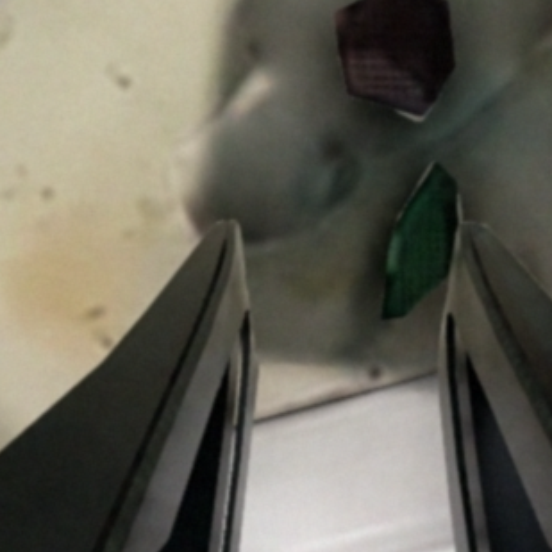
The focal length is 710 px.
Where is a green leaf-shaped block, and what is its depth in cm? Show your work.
Pixel: (438, 190)
Opposite edges: (407, 314), (440, 164)
Apparent size = sqrt((440 - 407)**2 + (314 - 164)**2) = 154 px
Actual size ~ 2.5 cm
Depth = focal length * actual size / apparent size = 710 * 2.5 / 154 = 11.5 cm
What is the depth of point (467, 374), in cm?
9.2
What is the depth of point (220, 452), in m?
0.088
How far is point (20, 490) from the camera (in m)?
0.051
